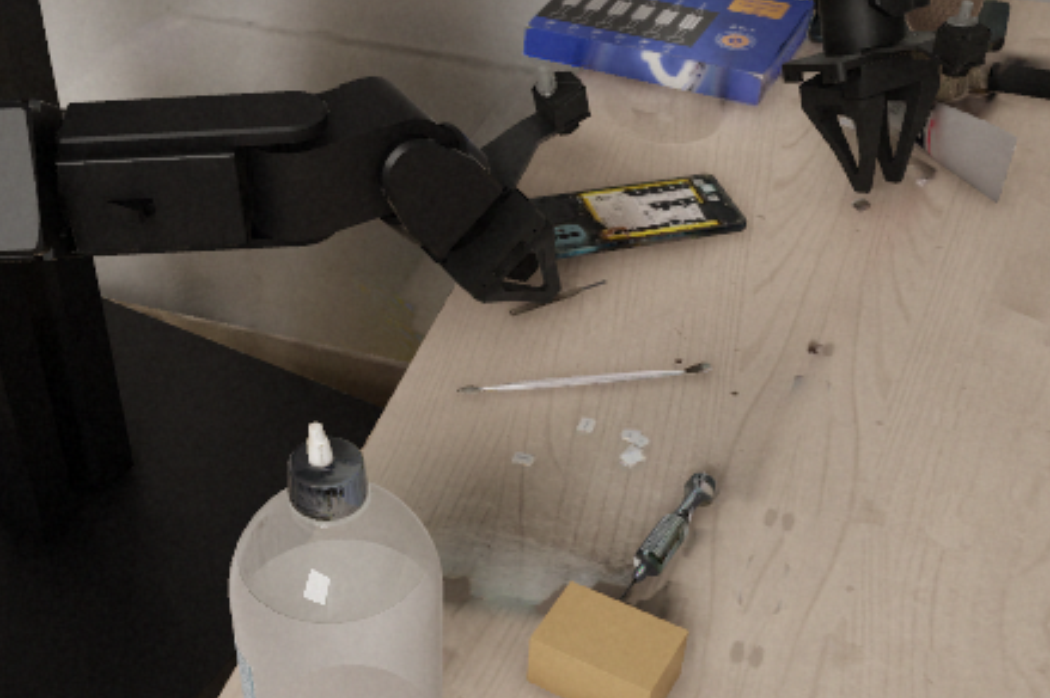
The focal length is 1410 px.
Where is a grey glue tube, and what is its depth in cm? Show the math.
Position in the image: (986, 166)
Opposite edges: (954, 174), (981, 119)
Apparent size = sqrt((981 - 954)^2 + (174 - 119)^2) = 61 px
Real size ≈ 4.8 cm
Depth = focal length * real size / apparent size = 1410 * 4.8 / 61 = 111.0 cm
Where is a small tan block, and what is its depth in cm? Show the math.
Position in the image: (608, 646)
Opposite edges: (538, 624), (672, 685)
Apparent size = sqrt((672 - 538)^2 + (685 - 624)^2) = 147 px
Real size ≈ 7.4 cm
Depth = focal length * real size / apparent size = 1410 * 7.4 / 147 = 71.0 cm
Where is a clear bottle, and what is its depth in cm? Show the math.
Position in the image: (376, 641)
Opposite edges: (242, 677), (442, 677)
Apparent size = 442 - 242 = 200 px
Real size ≈ 8.4 cm
Depth = focal length * real size / apparent size = 1410 * 8.4 / 200 = 59.2 cm
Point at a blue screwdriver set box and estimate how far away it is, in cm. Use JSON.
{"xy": [675, 44], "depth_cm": 118.8}
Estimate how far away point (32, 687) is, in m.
1.355
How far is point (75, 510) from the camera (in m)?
1.521
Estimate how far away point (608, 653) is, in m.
0.694
